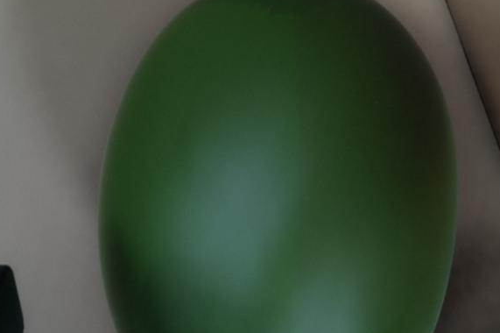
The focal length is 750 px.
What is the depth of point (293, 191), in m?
0.095
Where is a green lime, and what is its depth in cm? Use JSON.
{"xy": [278, 117], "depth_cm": 9.7}
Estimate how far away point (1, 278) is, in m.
0.083
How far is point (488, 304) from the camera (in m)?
0.164
